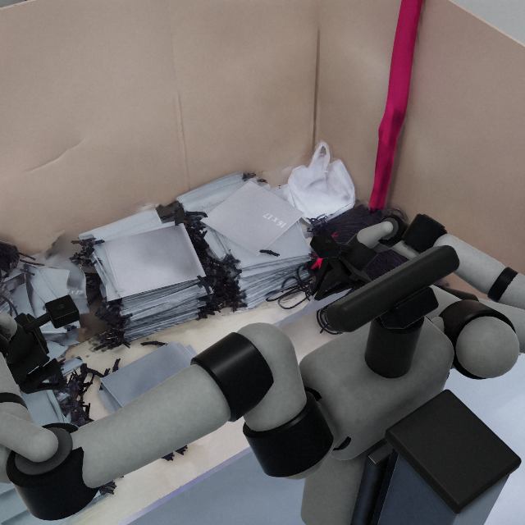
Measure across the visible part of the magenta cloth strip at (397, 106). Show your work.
Physical span ≈ 4.3 cm
Endpoints: (385, 105), (406, 108)
Apparent span = √((406 − 385)² + (108 − 105)²) = 21 px
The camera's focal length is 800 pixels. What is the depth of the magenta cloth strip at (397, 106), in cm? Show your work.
Depth = focal length × physical span ÷ apparent span = 800 × 4.3 ÷ 21 = 163.8 cm
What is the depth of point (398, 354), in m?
0.951
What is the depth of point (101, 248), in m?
1.619
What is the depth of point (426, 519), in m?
0.995
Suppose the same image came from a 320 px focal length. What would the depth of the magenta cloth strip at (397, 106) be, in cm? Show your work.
Depth = focal length × physical span ÷ apparent span = 320 × 4.3 ÷ 21 = 65.5 cm
